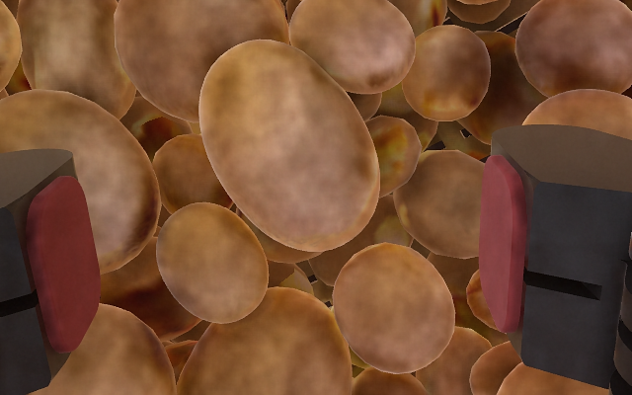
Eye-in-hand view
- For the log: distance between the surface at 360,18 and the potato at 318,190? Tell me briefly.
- Roughly 0.056 meters in a straight line.
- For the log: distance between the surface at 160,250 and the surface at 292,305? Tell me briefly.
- Roughly 0.057 meters in a straight line.
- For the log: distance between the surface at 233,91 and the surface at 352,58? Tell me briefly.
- Roughly 0.039 meters in a straight line.
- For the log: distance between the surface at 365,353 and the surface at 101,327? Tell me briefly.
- Roughly 0.094 meters in a straight line.
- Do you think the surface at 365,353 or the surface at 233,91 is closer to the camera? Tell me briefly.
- Closer: the surface at 233,91
